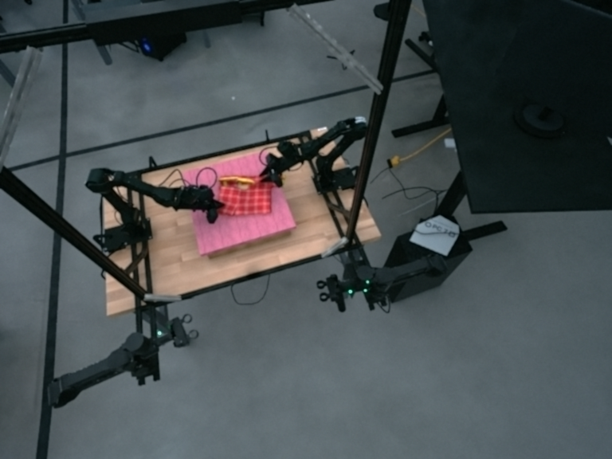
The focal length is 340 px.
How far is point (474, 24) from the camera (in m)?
2.259
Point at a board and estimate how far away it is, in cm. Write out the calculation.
Pixel: (229, 232)
Endpoints: (196, 236), (289, 210)
Size in pixels = sqrt((289 - 196)^2 + (236 - 210)^2) = 97 px
True size: about 42.4 cm
Distance = focal length * true size / size in pixels = 340 * 42.4 / 97 = 148.6 cm
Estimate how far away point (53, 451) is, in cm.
190.1
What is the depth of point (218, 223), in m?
1.501
